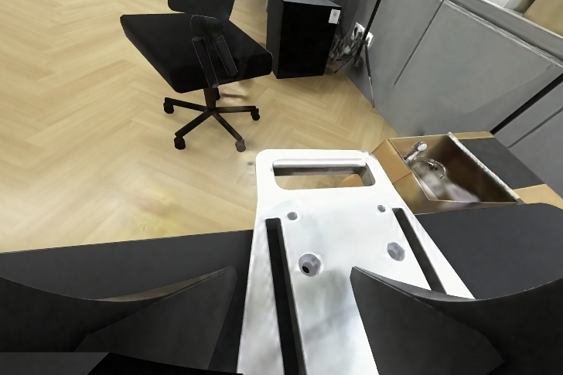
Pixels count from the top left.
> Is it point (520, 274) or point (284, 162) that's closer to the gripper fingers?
point (284, 162)
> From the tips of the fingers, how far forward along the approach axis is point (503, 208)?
approximately 11.6 cm
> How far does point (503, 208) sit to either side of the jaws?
right by 25.0 cm
